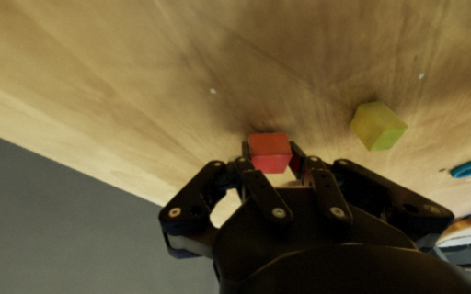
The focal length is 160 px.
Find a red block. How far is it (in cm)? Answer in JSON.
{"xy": [271, 152], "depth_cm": 14.6}
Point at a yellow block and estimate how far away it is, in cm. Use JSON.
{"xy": [375, 135], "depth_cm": 13.6}
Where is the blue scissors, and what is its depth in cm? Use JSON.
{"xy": [455, 172], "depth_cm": 24.1}
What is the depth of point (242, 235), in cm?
6.8
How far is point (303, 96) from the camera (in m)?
0.14
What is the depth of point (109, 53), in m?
0.11
